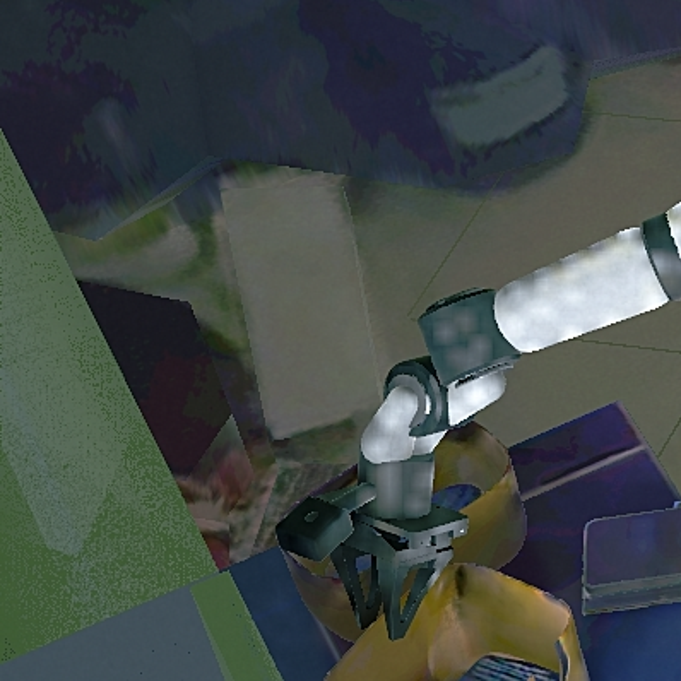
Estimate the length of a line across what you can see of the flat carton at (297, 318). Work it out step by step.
Actual span ≈ 13.4 cm
Endpoints: (246, 329), (367, 305)
Span in the image = √((367 − 246)² + (329 − 305)²) = 123 px
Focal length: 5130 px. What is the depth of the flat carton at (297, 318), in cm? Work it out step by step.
Depth = focal length × actual span ÷ span in the image = 5130 × 13.4 ÷ 123 = 558.9 cm
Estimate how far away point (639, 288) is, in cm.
374.5
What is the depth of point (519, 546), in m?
4.040
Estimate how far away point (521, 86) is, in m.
5.704
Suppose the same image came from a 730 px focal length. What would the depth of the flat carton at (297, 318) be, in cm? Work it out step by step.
Depth = focal length × actual span ÷ span in the image = 730 × 13.4 ÷ 123 = 79.5 cm
